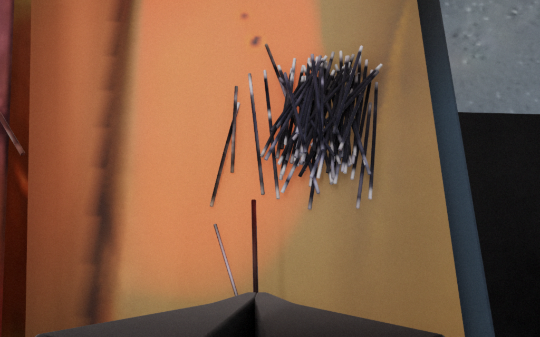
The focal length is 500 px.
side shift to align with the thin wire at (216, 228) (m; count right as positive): -0.016
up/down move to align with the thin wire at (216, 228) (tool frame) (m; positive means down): -0.006
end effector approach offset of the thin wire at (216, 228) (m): 0.054
